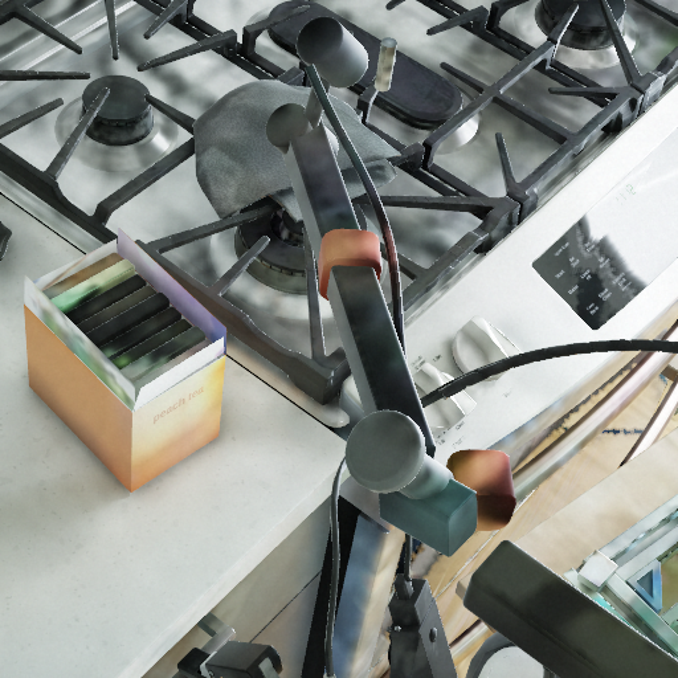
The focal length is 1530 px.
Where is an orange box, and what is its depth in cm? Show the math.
Pixel: (64, 359)
Opposite edges: (47, 274), (208, 442)
Apparent span = √((208 - 47)² + (442 - 274)²) = 233 px
True span ≈ 18.2 cm
Depth = focal length × true span / apparent span = 1530 × 18.2 / 233 = 119.5 cm
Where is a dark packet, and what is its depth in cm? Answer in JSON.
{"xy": [130, 314], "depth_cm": 113.9}
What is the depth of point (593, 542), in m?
1.390
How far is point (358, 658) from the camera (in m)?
1.472
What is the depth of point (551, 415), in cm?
131.0
